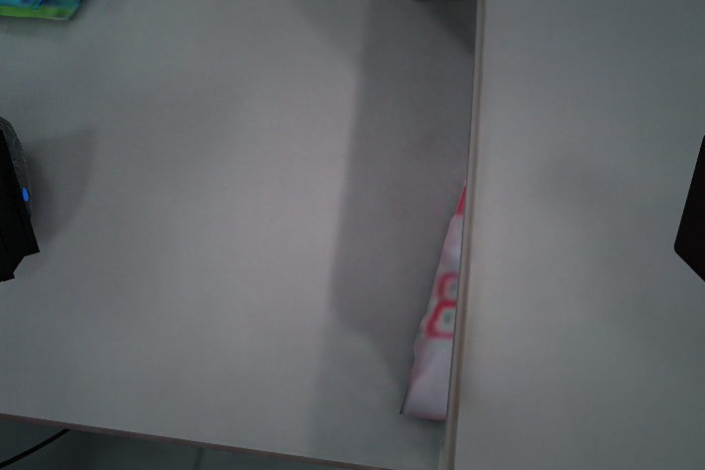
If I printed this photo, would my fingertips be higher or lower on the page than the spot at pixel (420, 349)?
higher

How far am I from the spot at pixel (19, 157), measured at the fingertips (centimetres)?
42.5 centimetres

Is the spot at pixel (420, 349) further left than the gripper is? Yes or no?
no

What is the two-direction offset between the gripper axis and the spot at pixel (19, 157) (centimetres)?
left: 25.2 centimetres, down: 10.6 centimetres

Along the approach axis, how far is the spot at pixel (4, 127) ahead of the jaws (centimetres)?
32.9 centimetres

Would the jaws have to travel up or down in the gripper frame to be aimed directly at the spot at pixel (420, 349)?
down

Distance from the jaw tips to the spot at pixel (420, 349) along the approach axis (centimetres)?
23.3 centimetres

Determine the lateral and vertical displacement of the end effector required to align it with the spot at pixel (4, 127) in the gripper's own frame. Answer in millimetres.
left: 259 millimetres, down: 84 millimetres

